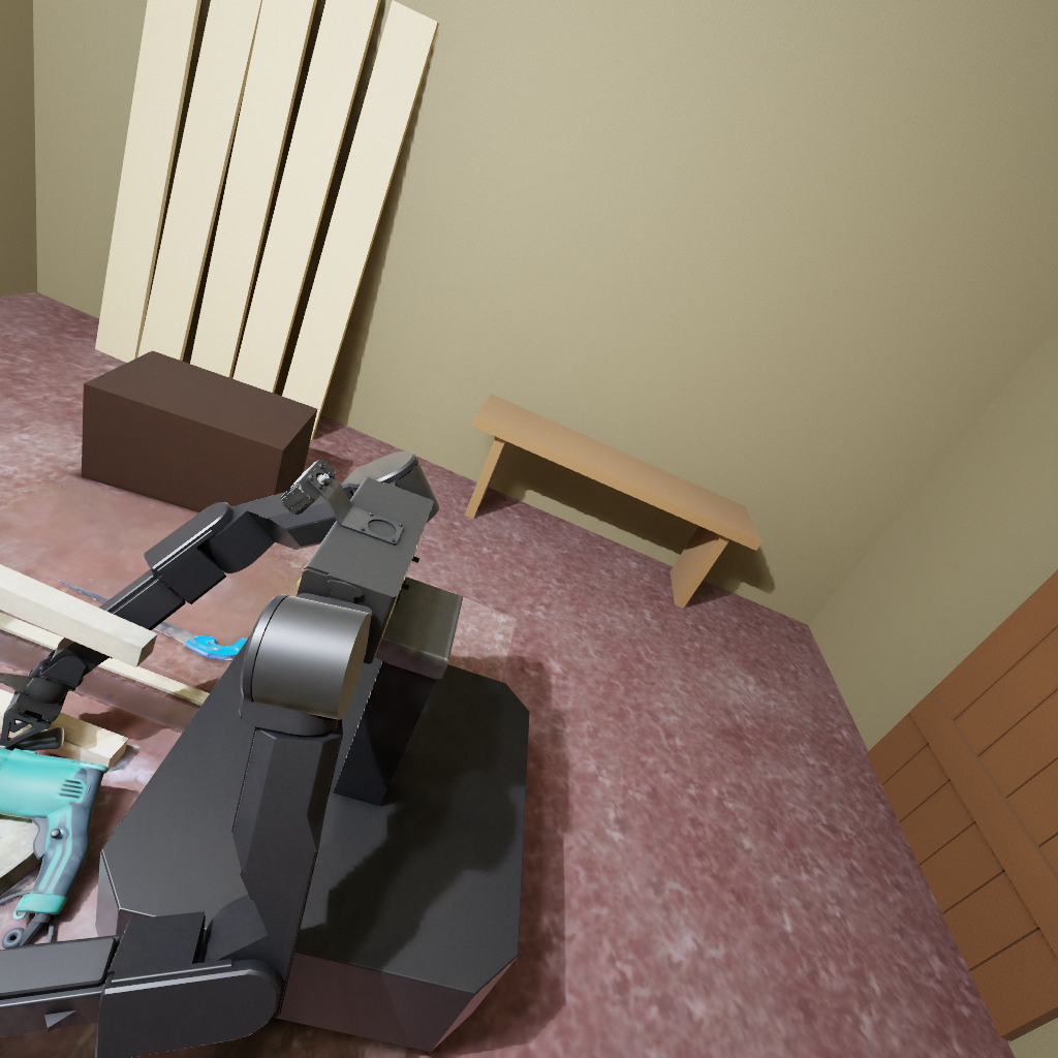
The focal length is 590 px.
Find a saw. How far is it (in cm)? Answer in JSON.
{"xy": [229, 653], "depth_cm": 140.7}
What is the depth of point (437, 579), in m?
1.991
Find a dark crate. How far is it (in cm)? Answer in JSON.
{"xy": [178, 433], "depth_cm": 166.9}
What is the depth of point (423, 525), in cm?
85.9
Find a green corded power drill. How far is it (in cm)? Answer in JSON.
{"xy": [61, 843], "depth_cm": 92.6}
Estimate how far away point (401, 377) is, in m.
2.527
